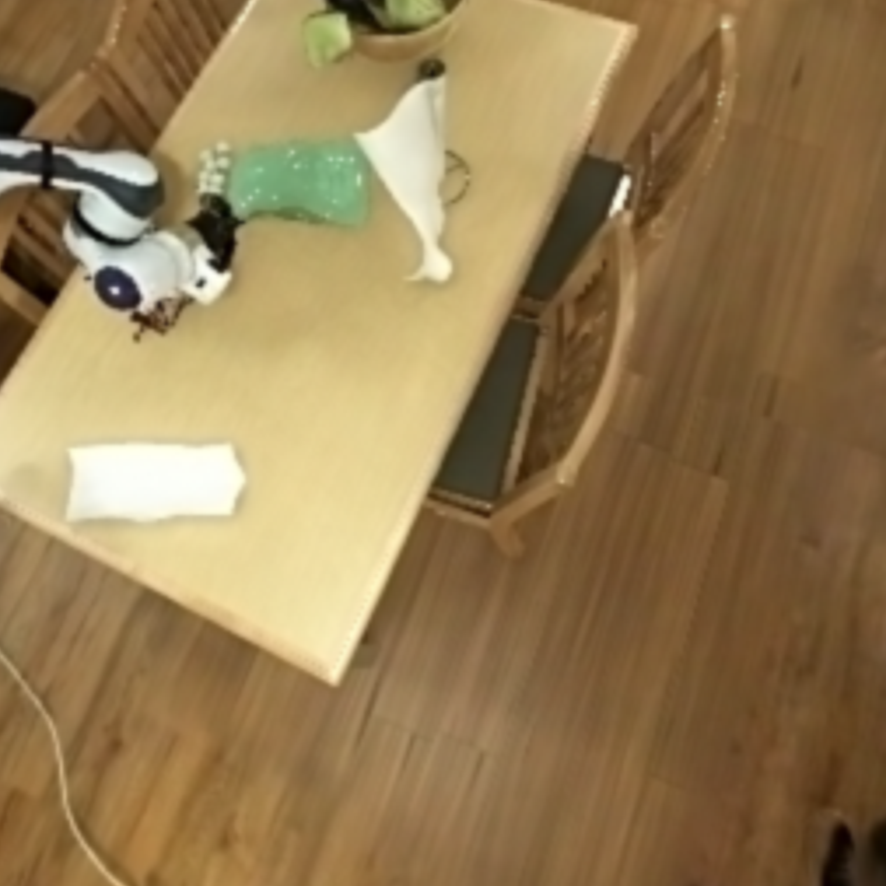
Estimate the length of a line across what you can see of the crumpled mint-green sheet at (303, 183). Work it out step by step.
Real span: about 23.4 cm
Edge pixels: (232, 183), (366, 183)
Span in pixels = 366 - 232 = 134 px
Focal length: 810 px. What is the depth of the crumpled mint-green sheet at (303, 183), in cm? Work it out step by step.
Depth = focal length * real span / span in pixels = 810 * 23.4 / 134 = 141.4 cm
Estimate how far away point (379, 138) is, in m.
1.23
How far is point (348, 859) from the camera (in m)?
1.79
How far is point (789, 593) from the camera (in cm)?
186.9
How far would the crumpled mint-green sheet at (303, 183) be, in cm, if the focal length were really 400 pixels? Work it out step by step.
Depth = focal length * real span / span in pixels = 400 * 23.4 / 134 = 69.9 cm
